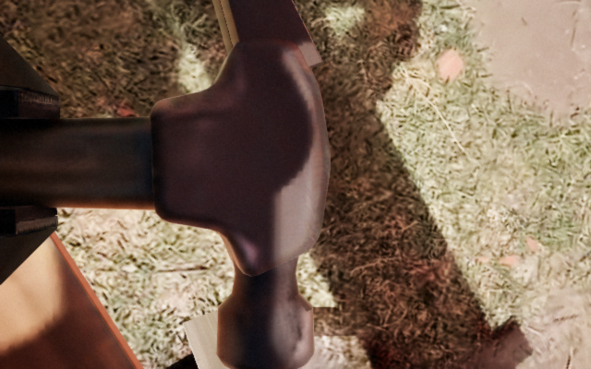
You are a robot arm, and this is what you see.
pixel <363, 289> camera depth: 103.1 centimeters.
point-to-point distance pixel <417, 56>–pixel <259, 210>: 97.0 centimeters.
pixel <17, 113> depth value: 13.8 centimeters.
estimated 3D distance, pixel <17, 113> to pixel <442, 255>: 101.0 centimeters.
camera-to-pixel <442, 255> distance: 107.7 centimeters.
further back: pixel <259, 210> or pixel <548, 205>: Pixel <548, 205>.
